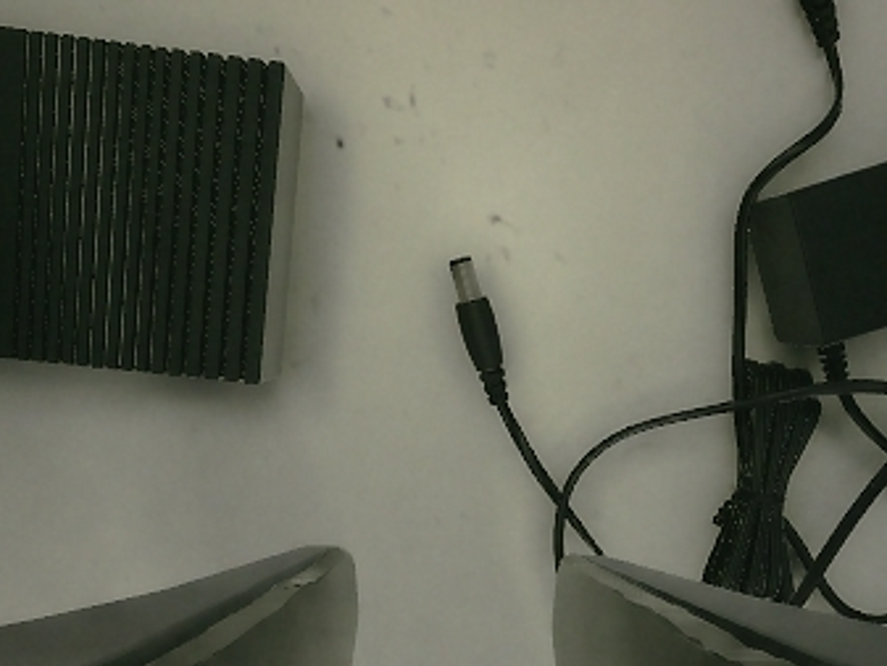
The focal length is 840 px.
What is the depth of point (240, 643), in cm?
4.7
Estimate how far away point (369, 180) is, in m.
0.198
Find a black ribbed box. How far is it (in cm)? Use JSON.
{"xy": [67, 135], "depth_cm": 16.7}
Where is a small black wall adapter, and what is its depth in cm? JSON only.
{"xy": [838, 293], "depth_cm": 18.0}
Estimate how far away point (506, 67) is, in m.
0.196
